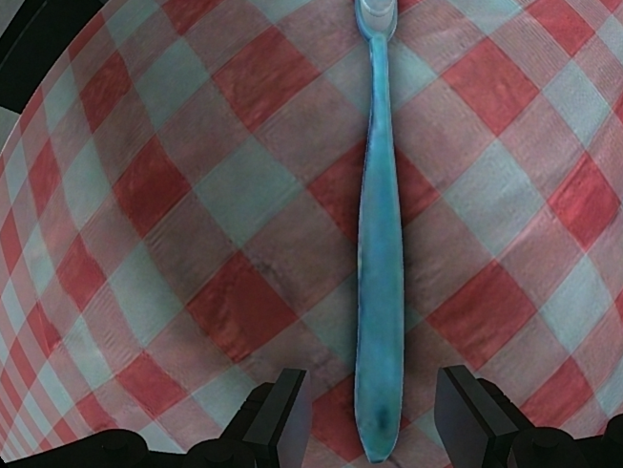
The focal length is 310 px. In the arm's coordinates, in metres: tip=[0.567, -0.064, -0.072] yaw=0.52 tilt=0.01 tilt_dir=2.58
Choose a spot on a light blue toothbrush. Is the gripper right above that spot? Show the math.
Light blue toothbrush: at (371, 424)
Going straight down, the gripper lands at: (373, 385)
Error right in the image ≈ 0.000 m
Error up in the image ≈ -0.016 m
Image right, in the arm's axes = (cos(yaw), sin(yaw)) = (cos(0.52), sin(0.52)) = (0.868, 0.497)
Image up, in the arm's axes = (-sin(yaw), cos(yaw)) = (-0.497, 0.868)
Move = error right · image right + error up · image up = 0.000 · (0.868, 0.497) + (-0.016) · (-0.497, 0.868) = (0.008, -0.014) m
Target = tip + move = (0.567, -0.064) + (0.008, -0.014) = (0.575, -0.078) m
Distance to move = √(0.008² + (-0.014)²) = 0.016 m
Lined up (within 0.02 m)? 0.016 < 0.02, so yes
